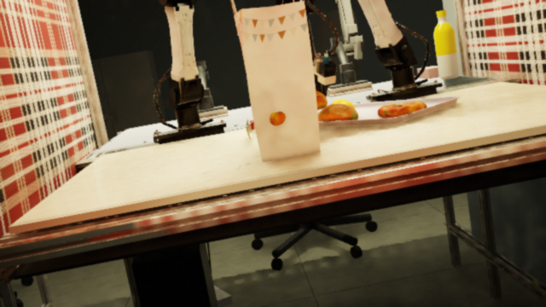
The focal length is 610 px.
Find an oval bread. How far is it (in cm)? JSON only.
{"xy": [341, 113], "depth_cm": 134.8}
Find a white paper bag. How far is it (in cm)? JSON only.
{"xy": [275, 77], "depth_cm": 104.8}
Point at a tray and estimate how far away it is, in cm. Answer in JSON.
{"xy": [366, 108], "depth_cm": 159.4}
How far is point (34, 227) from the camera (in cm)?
92.3
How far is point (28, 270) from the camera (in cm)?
95.5
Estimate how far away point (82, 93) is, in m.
1.858
